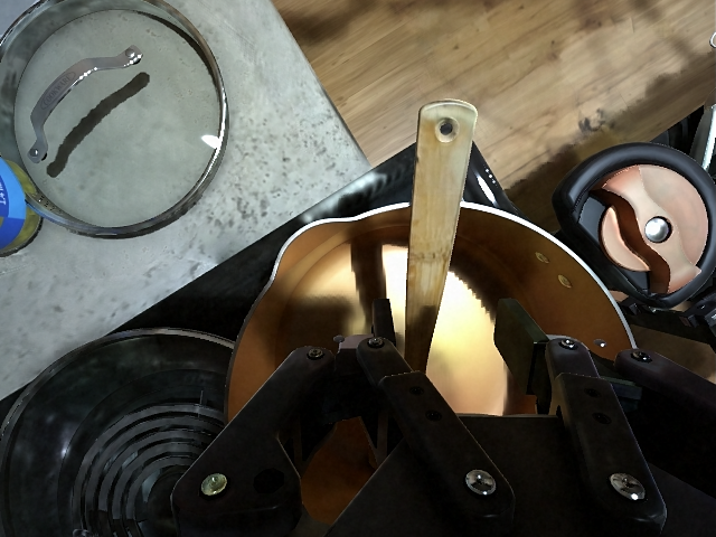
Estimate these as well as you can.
The wooden spoon at <427, 216> has a depth from the camera of 8 in.
The surface at <374, 316> has a depth from the camera of 6 in.
The surface at <706, 26> has a depth from the camera of 47 in.
The surface at <269, 201> has a depth from the camera of 15 in.
The surface at <167, 236> has a depth from the camera of 15 in.
The surface at <663, 185> has a depth from the camera of 7 in.
Judging by eye, the surface at <461, 40> is 48 in from the camera.
